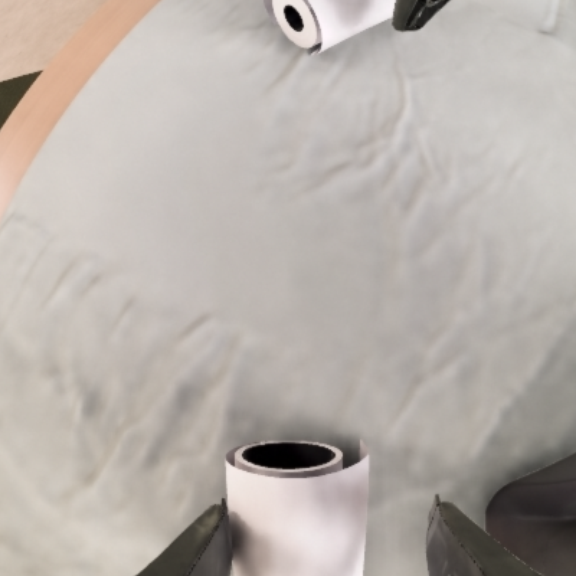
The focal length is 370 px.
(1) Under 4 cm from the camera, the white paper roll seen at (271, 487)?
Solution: no
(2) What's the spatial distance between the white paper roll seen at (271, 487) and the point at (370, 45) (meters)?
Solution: Somewhere around 0.154 m.
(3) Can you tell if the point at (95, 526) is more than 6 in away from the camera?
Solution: no
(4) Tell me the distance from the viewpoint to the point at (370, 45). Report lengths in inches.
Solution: I'd say 4.8 in.
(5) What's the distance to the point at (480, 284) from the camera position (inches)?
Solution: About 4.2 in from the camera.
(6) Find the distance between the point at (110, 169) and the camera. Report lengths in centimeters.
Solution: 11.9 cm.
